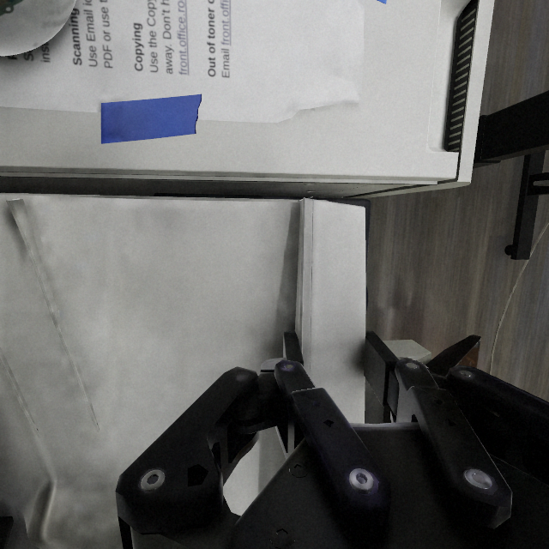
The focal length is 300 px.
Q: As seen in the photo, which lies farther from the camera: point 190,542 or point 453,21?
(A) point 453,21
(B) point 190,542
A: A
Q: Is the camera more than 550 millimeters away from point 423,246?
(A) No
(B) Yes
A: B
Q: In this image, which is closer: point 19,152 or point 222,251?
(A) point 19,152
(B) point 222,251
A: B
